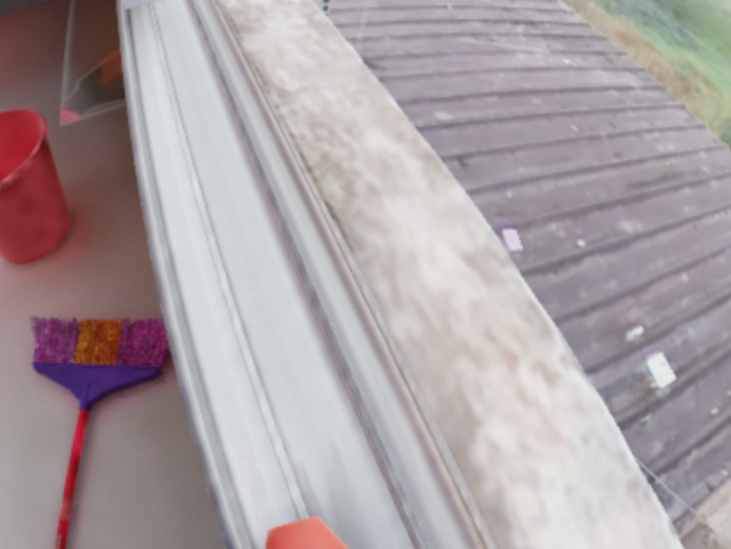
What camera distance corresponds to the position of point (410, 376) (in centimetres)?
18.6

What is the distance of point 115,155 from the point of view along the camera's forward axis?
55.00 inches

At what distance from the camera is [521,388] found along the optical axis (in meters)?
0.19

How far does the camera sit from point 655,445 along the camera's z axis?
58.86 inches

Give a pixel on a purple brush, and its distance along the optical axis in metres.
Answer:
(56, 350), 1.006 metres

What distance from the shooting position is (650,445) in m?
1.49

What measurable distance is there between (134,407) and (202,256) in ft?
2.97

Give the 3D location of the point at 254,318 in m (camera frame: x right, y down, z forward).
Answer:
(-0.042, 0.017, 0.193)

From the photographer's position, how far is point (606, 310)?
5.948ft

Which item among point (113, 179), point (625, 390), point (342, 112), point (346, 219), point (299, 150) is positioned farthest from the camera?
point (625, 390)

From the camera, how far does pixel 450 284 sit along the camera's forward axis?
215 mm

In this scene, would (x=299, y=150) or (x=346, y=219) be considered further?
(x=299, y=150)

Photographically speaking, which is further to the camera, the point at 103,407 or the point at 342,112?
the point at 103,407

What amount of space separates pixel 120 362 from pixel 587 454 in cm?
101.3

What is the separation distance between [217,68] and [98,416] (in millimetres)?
912

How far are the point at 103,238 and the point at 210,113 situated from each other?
1114mm

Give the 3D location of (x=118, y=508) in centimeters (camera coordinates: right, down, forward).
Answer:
(-46.2, 44.5, 84.7)

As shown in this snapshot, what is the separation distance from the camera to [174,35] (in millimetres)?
317
